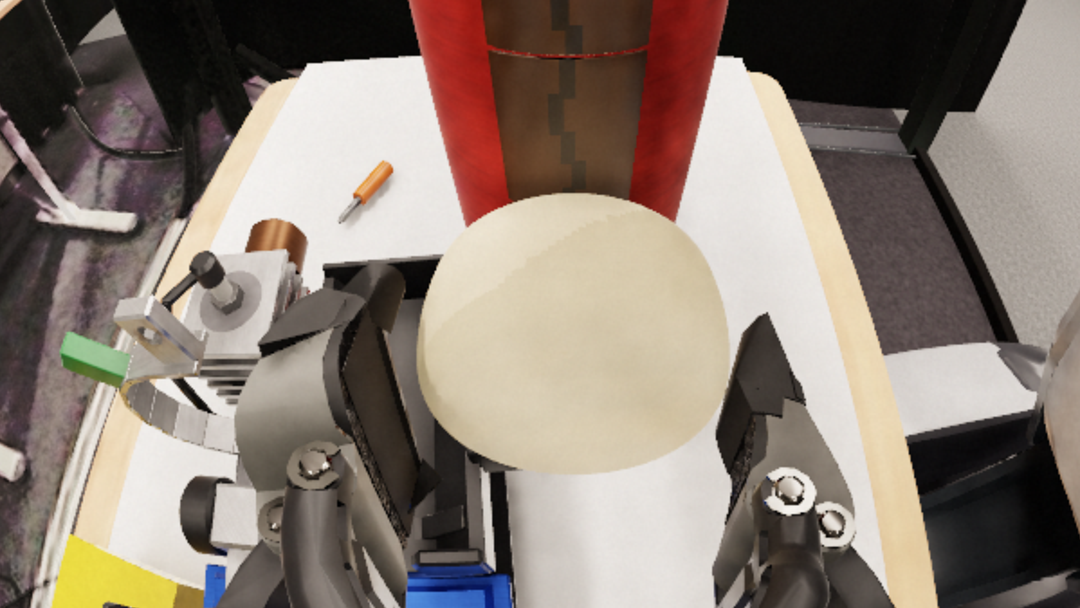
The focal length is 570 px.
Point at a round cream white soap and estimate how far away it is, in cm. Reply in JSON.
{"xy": [622, 356], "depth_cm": 9.6}
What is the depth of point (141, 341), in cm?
13.9
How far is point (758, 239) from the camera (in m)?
0.429
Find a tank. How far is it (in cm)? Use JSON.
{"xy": [536, 36], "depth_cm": 8.2}
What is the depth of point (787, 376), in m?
0.106
